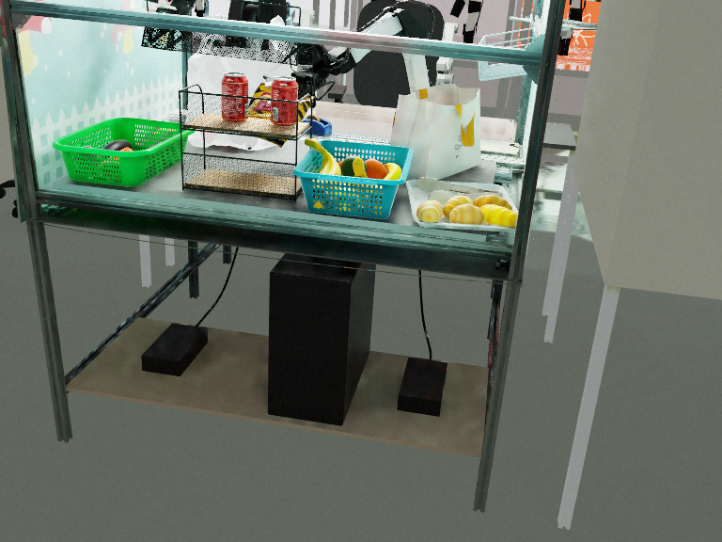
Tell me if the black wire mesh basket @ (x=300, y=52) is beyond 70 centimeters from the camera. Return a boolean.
True
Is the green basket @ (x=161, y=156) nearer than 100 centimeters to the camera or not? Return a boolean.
False
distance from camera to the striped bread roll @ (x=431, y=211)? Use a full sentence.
From the lens, the striped bread roll @ (x=431, y=211) is about 174 centimeters away.
